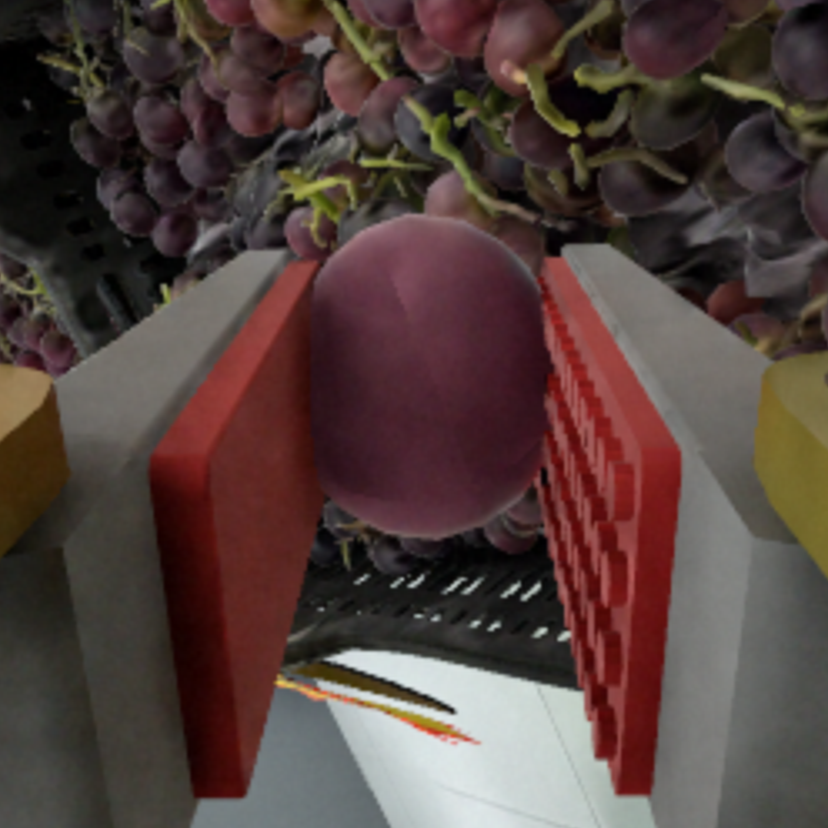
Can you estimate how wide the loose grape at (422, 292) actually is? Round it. 0.02 m
